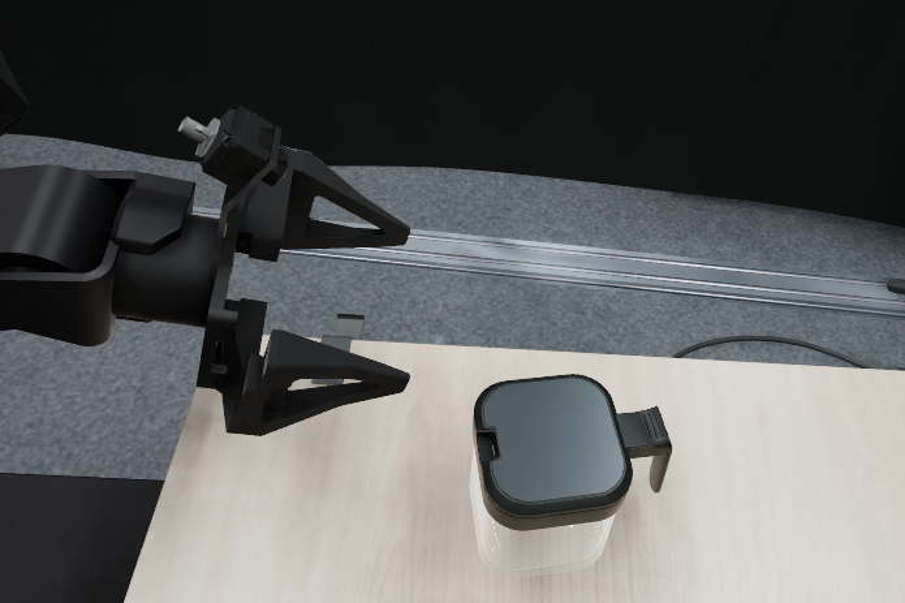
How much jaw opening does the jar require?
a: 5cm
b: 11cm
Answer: b
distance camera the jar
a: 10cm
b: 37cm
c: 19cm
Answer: b
